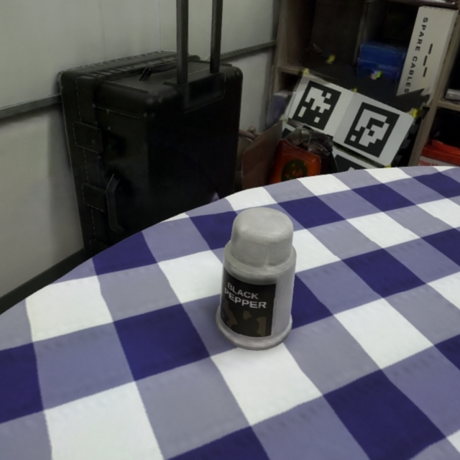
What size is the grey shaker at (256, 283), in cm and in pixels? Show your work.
Real span ~ 7.9 cm
Edges: (252, 350), (261, 207)
Span in pixels = sqrt((261 - 252)**2 + (350 - 207)**2) = 143 px
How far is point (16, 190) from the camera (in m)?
1.063
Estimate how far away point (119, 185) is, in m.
1.085
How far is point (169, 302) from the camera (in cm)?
26.4
